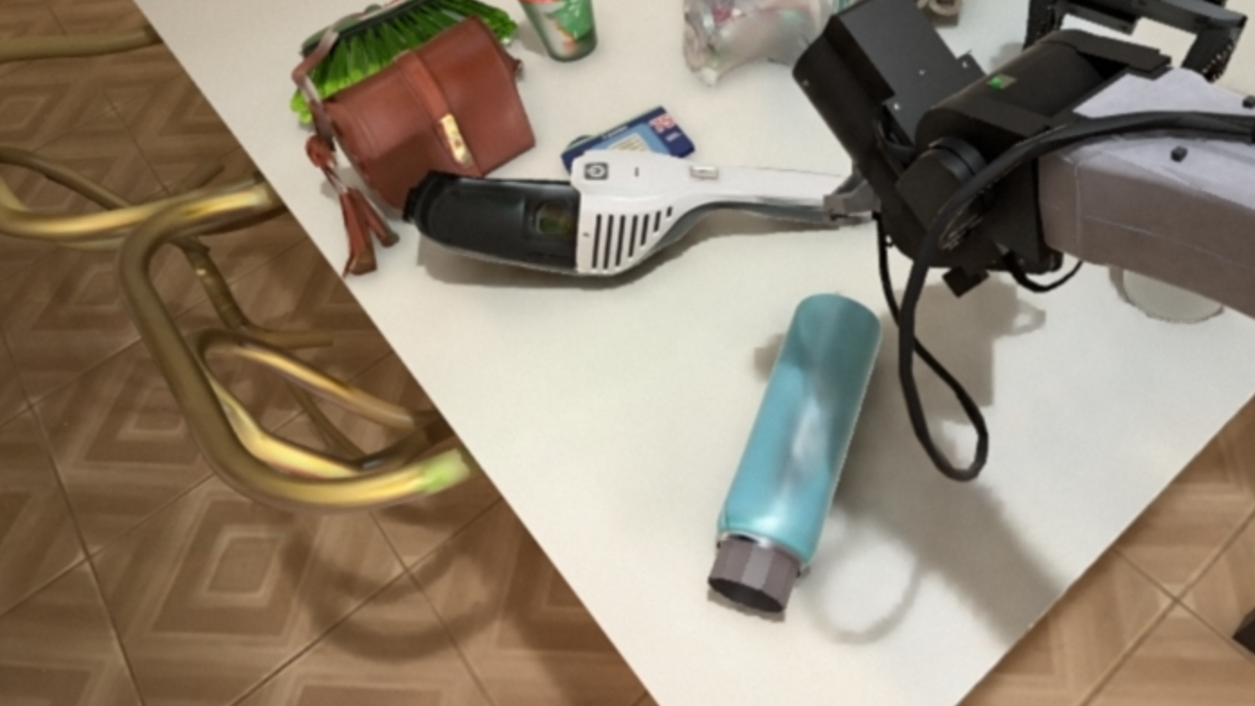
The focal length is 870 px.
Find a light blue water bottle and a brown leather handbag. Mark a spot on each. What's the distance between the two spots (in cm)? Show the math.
Light blue water bottle: at (816, 343), depth ≈ 65.7 cm
Brown leather handbag: at (460, 103), depth ≈ 87.0 cm
Difference in the image plane ≈ 41.0 cm
Depth difference = 87.0 - 65.7 = 21.3 cm
Straight-line distance = √(difference in the image plane² + depth difference²) = √(41.0² + 21.3²) = 46.2 cm
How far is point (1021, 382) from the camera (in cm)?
69.9
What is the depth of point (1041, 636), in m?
1.287
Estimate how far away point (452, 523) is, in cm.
151.1
